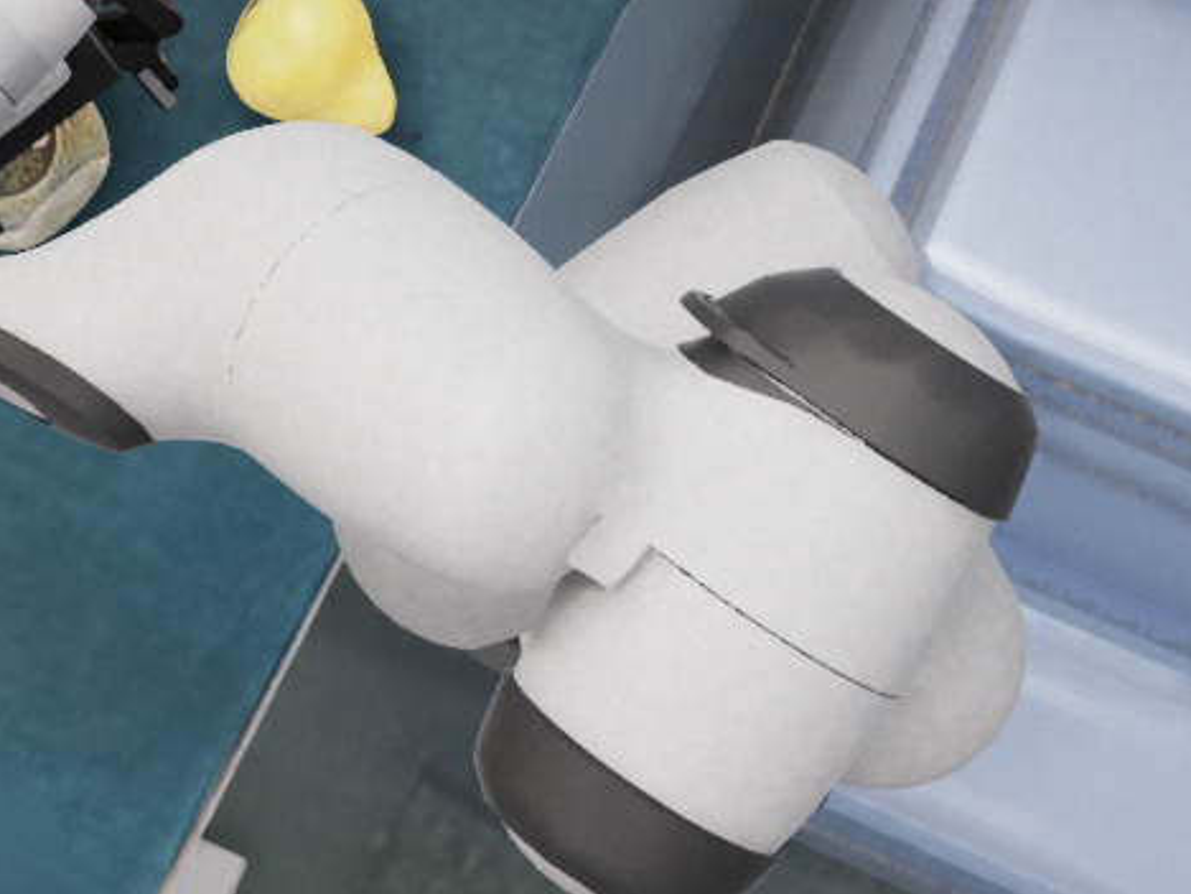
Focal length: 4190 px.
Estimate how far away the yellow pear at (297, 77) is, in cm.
202.2
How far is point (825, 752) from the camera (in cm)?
129.6
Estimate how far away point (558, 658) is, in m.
1.31
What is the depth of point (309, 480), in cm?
131.5
